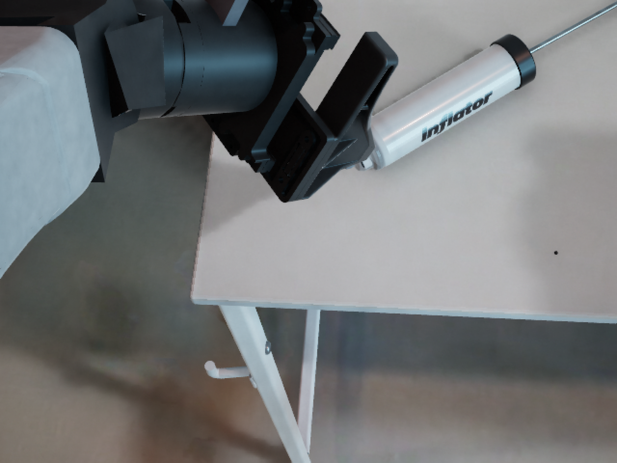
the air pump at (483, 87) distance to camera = 60.0 cm
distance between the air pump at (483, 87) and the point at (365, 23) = 11.9 cm
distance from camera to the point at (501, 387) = 131.2 cm
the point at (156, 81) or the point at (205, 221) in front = the point at (156, 81)
